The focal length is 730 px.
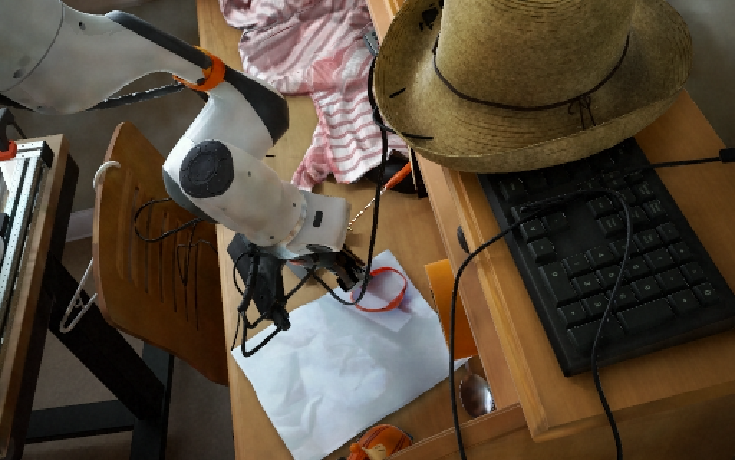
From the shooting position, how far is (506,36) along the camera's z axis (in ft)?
1.894

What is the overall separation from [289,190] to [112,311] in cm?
40.6

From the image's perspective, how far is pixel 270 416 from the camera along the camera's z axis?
0.983 metres

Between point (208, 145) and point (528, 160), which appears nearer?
point (528, 160)

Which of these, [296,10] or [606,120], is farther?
[296,10]

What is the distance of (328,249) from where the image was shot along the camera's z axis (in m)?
0.888

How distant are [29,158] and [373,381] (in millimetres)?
766

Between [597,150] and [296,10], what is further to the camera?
[296,10]

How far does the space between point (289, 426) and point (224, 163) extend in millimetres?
380

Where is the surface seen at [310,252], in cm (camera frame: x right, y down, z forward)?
(-7.0, 2.8, 90.7)

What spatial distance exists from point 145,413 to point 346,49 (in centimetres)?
93.3

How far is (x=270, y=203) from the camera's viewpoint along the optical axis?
2.750 feet

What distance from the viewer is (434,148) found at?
66.9 centimetres

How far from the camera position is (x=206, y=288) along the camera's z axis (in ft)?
4.826

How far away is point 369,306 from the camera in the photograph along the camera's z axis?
106.9 centimetres

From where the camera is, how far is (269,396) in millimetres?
1001

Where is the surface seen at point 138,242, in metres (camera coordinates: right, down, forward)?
(-0.395, 0.021, 1.263)

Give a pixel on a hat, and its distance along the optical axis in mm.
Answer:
[481,52], 599 mm
